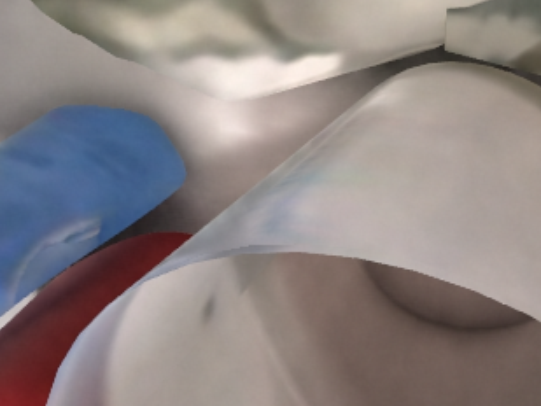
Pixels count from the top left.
Q1. Tell me how far into the scene pixel (256,391) sits, measured from the camera. I need it in m. Return JSON.
A1. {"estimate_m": 0.144}

Q2. Which is at less depth: pixel (107,237) or pixel (384,189)? Return JSON.
A2. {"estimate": "pixel (384,189)"}

Q3. the depth at pixel (13,244), in m? Return JSON.
A3. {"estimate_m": 0.177}

